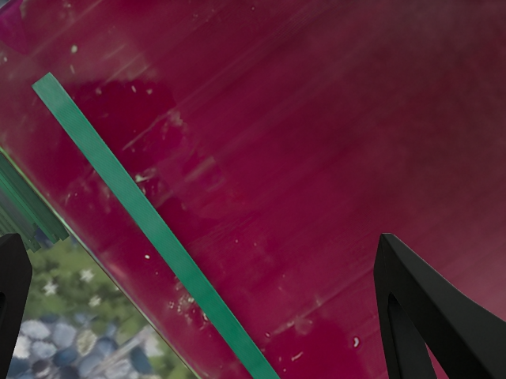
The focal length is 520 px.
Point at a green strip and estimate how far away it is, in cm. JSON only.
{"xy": [62, 112], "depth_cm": 33.2}
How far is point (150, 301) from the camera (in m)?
0.359
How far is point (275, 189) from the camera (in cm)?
34.5
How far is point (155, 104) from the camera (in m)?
0.333
